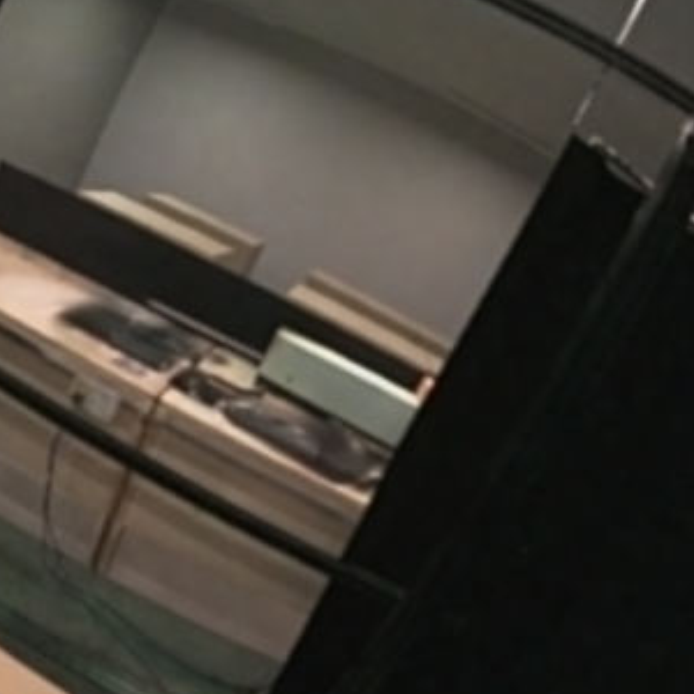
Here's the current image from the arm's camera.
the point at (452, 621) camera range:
1.4 m.
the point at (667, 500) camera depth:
1.2 m.
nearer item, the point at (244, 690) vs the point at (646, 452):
The point at (646, 452).
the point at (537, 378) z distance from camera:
1.4 m.
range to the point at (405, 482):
1.4 m.
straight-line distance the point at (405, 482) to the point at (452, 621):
0.4 m.
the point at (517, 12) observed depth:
1.1 m.
